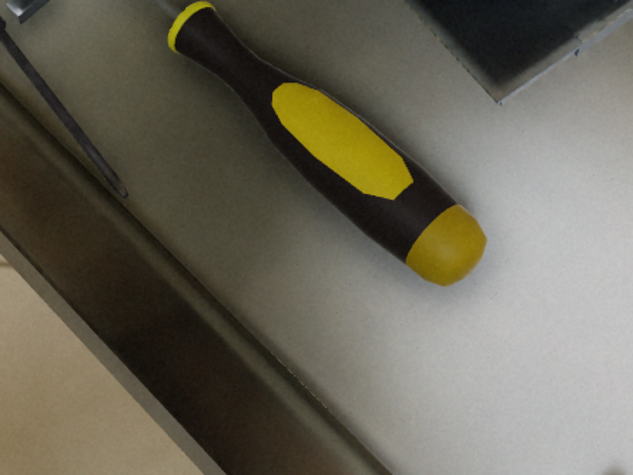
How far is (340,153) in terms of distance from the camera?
294mm

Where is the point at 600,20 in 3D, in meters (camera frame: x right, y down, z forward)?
(0.057, -0.043, 0.282)

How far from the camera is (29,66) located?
32.1cm

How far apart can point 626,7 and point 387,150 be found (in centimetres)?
5.6

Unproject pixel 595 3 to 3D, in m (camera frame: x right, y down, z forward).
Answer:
(0.056, -0.047, 0.284)

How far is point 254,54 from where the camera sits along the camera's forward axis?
313mm

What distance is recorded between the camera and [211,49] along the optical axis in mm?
312

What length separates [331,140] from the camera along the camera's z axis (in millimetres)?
296

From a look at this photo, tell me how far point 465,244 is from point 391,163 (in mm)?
23

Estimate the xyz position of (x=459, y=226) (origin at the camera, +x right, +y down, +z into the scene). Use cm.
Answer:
(2.9, -0.2, 28.8)

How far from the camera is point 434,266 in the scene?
11.34 inches

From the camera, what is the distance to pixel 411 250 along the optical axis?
0.290 m

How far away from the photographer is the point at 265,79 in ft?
1.007

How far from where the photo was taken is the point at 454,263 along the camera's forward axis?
0.287 m

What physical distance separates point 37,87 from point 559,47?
0.396ft
